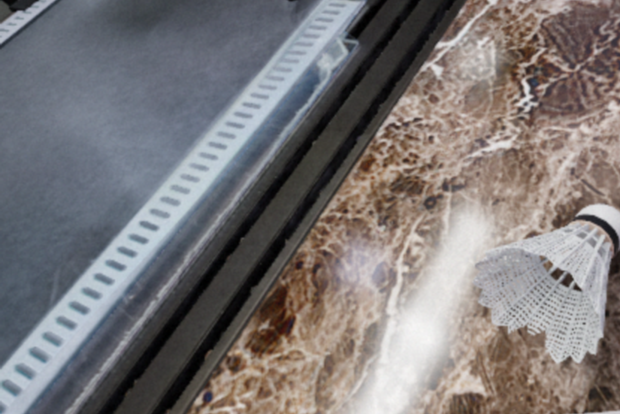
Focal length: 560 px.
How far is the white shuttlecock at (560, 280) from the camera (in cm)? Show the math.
True size ~ 5.6 cm
Opposite edges: (540, 234), (592, 354)
Size in the image = sqrt((592 - 540)**2 + (354 - 234)**2) = 131 px
Distance from the camera = focal length * true size / size in the image = 560 * 5.6 / 131 = 23.9 cm
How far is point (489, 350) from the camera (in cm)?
27.1
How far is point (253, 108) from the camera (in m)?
0.427
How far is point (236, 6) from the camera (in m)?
0.530
